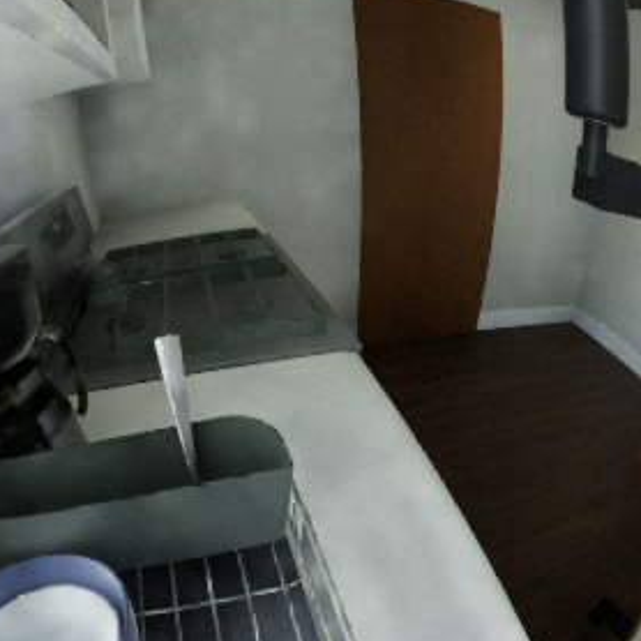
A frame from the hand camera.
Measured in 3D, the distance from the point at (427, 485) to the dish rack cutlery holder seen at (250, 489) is 26.5cm.
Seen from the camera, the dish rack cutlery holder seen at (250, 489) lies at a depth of 27.6cm.
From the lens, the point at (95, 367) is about 63.7cm away.
